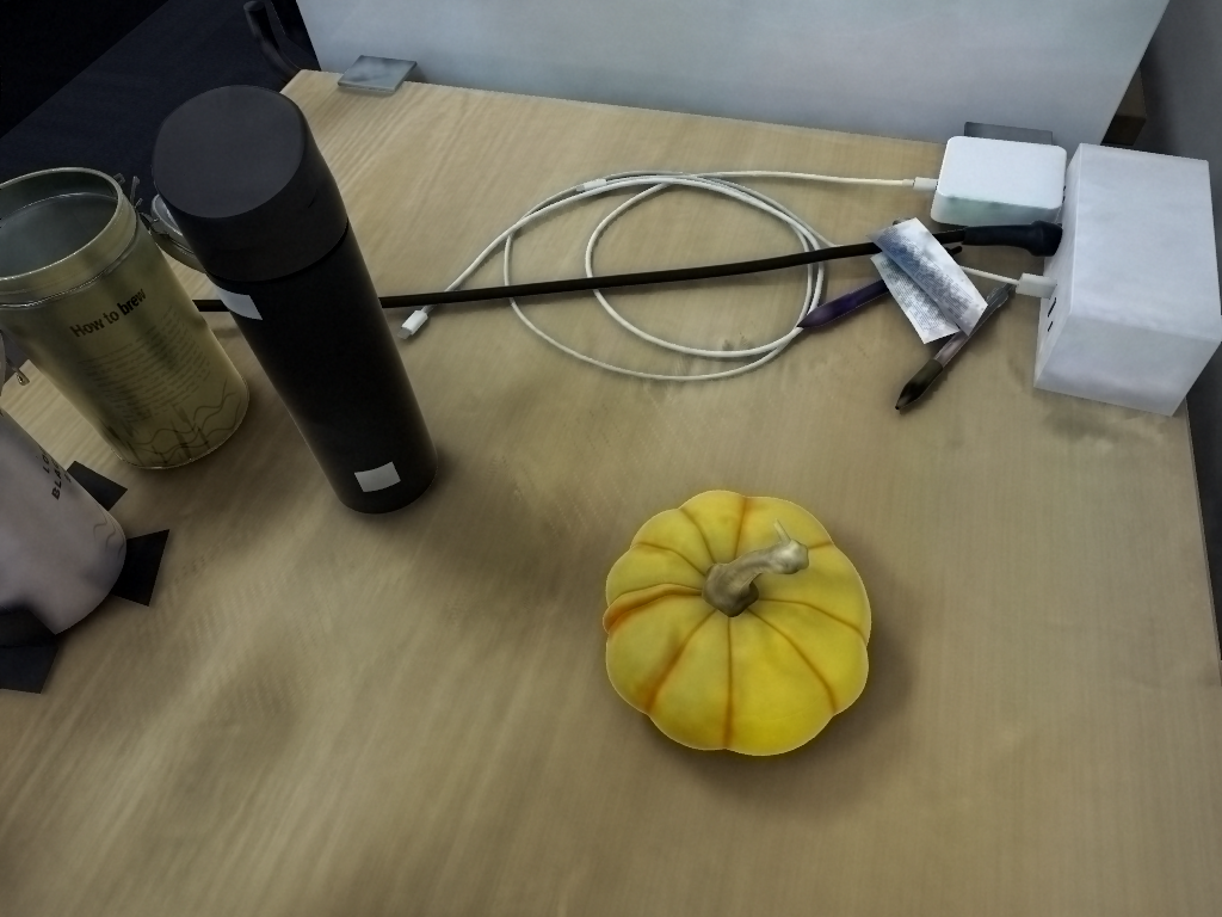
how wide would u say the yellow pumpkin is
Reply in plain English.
Measured across, the yellow pumpkin comes to 11.9 centimeters.

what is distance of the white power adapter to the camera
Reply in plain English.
From where the picture was taken, the white power adapter is about 57.1 centimeters away.

